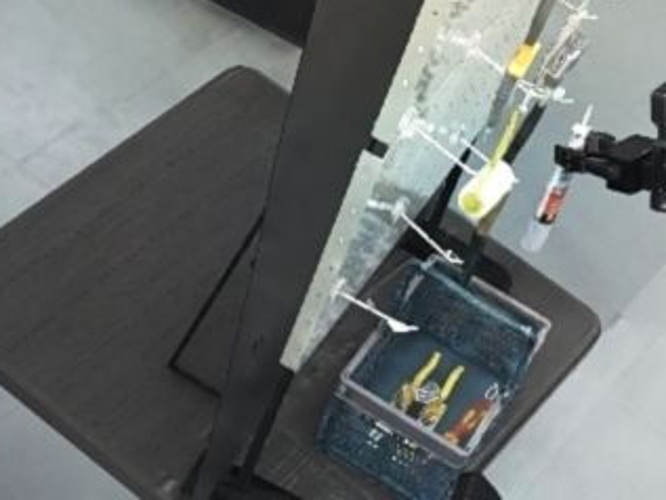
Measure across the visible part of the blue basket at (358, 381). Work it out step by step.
True span: about 33.1 cm
Edge pixels: (368, 480), (489, 286)
Span in pixels = sqrt((489 - 368)^2 + (480 - 286)^2) = 229 px
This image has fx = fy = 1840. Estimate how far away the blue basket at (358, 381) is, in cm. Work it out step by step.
Distance = focal length * true span / span in pixels = 1840 * 33.1 / 229 = 266.0 cm
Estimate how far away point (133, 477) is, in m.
2.435
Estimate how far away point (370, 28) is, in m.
2.025
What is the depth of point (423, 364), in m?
2.700
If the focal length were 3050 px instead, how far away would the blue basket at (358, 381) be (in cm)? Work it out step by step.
Distance = focal length * true span / span in pixels = 3050 * 33.1 / 229 = 440.9 cm
